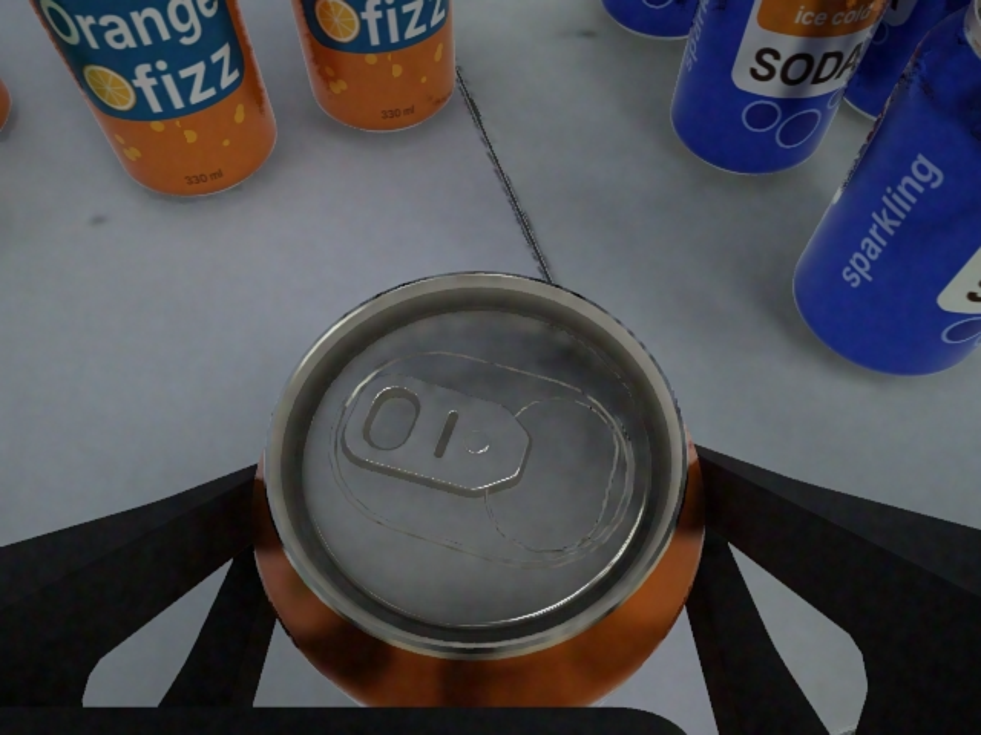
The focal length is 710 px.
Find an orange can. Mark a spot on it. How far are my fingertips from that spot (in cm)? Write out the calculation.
Where the fingertips would meet: pixel (480, 481), depth ≈ 12.6 cm
Orange can: pixel (463, 552), depth ≈ 8.7 cm
Ahead = object depth - fingertip depth = 8.7 - 12.6 = -3.9 cm
Right of the fingertips ≈ -0.2 cm
Down from the fingertips ≈ 0.3 cm
Total distance = √(ahead² + right² + down²) = √((-3.9)² + (-0.2)² + 0.3²) = 3.9 cm
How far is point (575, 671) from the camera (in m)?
0.09
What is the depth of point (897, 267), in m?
0.21
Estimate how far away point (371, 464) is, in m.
0.09
